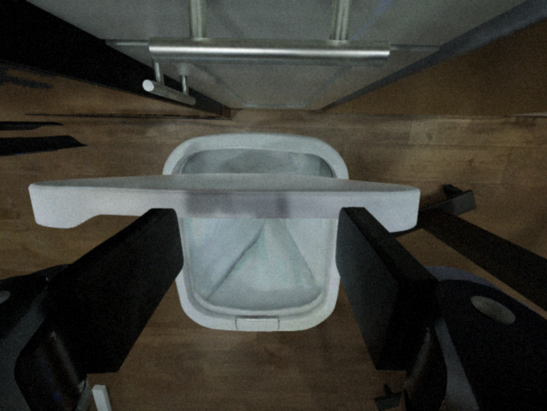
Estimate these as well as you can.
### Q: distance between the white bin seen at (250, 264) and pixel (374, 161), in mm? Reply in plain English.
Around 658 millimetres, point to point.

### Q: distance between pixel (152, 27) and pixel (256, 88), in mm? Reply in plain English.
Around 290 millimetres, point to point.

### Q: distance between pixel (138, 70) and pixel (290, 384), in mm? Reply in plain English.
Around 1628 millimetres, point to point.

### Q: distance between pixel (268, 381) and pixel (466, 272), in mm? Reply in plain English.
Around 1634 millimetres, point to point.

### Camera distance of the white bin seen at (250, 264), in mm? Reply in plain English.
It's 616 millimetres away.

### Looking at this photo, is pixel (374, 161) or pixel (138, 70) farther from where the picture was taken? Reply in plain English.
My answer is pixel (374, 161).

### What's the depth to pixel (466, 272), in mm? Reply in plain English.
I'd estimate 44 millimetres.

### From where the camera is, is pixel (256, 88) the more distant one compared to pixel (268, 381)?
Nope.

